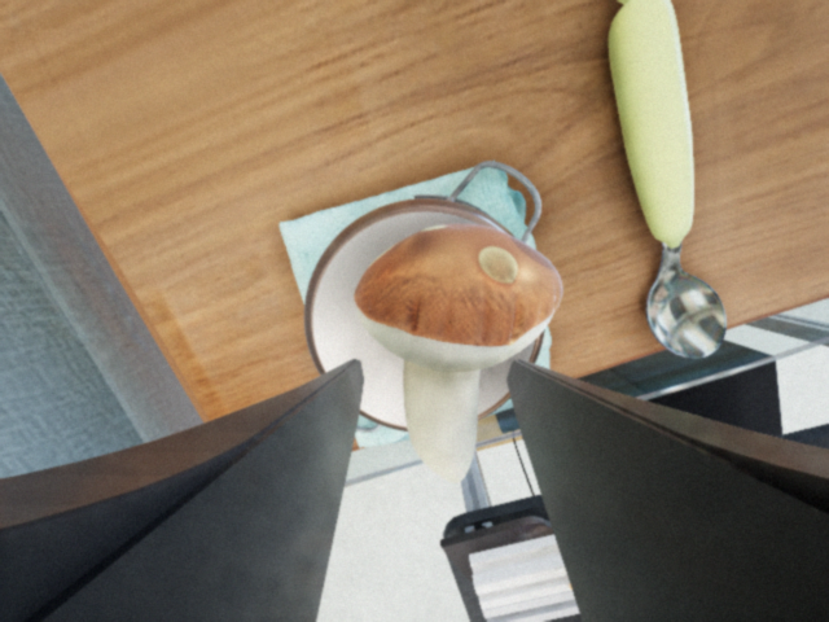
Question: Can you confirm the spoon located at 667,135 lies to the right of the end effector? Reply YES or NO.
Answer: YES

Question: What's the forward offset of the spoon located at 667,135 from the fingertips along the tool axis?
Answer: 2.6 in

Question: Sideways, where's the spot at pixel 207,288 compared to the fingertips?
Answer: 4.1 in to the left

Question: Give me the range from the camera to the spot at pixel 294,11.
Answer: 4.7 in

